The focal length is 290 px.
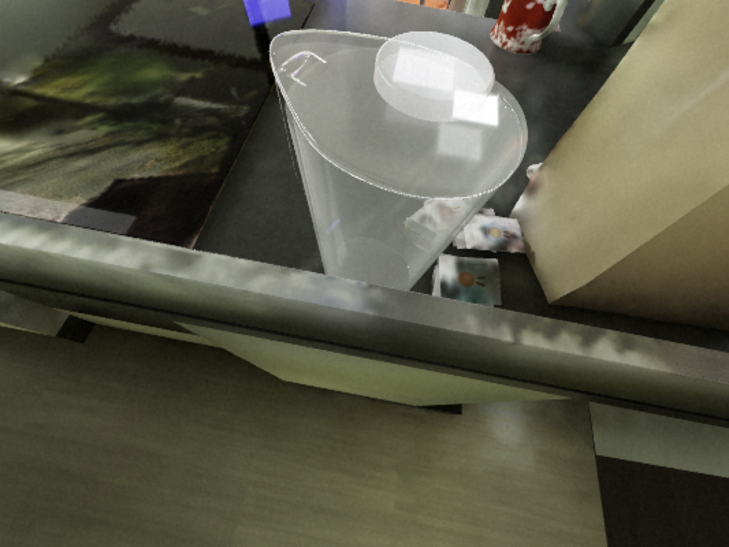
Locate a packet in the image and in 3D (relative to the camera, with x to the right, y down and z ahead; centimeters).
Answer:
(509, 231), at (16.1, -4.7, 32.2)

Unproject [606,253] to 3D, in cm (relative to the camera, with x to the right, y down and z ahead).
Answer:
(19.8, -1.6, 23.7)

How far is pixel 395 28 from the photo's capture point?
1.666ft

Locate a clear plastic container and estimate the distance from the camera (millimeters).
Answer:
(400, 224), 136 millimeters

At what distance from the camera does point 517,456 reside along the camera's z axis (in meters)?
1.007

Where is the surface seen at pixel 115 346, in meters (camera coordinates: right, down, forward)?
(-0.905, 0.266, 1.049)

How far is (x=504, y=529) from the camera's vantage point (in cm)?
91.6

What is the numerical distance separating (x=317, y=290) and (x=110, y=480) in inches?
47.52

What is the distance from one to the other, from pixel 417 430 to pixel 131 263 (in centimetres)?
105.9

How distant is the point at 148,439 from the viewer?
36.93 inches

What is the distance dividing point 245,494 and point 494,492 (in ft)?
2.631

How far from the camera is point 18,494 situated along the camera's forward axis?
85.4 cm

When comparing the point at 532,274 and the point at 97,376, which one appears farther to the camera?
the point at 97,376

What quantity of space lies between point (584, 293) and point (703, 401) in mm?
108

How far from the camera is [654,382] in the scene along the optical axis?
0.654 ft

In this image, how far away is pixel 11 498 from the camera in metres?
0.849

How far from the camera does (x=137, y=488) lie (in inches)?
34.76

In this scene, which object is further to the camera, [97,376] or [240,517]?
[97,376]

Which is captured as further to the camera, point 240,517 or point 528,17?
point 240,517
